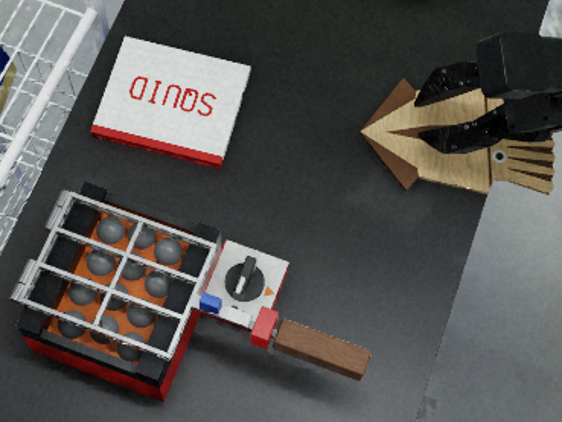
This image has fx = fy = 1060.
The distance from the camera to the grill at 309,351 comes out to 90.5 cm.
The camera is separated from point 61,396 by 98.9 cm.
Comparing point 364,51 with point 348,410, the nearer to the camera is point 348,410.
